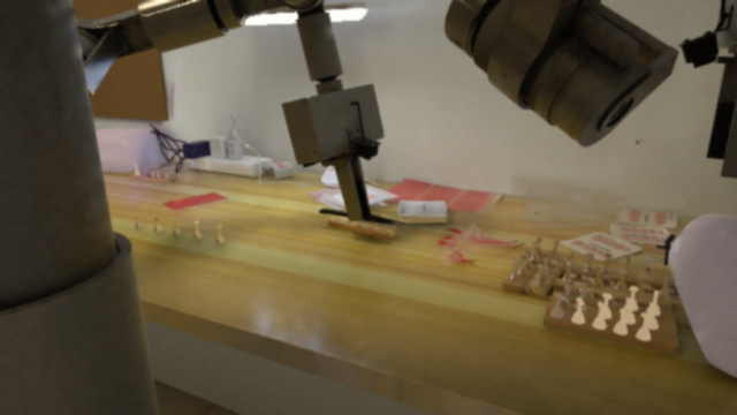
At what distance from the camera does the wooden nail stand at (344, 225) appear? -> 78.9 cm.
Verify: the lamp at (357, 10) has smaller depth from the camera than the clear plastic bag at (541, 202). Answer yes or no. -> Yes.
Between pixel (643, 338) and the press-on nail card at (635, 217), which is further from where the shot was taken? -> The press-on nail card at (635, 217).
